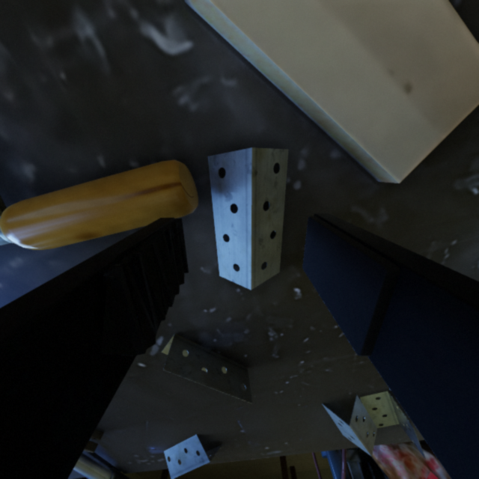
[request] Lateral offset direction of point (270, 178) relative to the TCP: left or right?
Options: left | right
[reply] right
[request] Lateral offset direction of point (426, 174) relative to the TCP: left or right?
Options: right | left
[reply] right
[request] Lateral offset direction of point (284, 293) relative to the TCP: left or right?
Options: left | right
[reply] right
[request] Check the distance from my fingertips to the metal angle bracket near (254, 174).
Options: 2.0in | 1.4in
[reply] 1.4in
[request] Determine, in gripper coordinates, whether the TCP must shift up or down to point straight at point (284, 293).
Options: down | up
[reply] down
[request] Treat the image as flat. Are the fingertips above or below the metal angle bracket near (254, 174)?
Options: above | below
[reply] below
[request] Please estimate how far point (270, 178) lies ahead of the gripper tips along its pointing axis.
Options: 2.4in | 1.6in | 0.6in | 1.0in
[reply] 1.0in
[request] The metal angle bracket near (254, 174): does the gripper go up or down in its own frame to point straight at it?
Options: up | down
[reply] up
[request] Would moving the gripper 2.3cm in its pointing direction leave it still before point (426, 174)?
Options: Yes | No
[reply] Yes
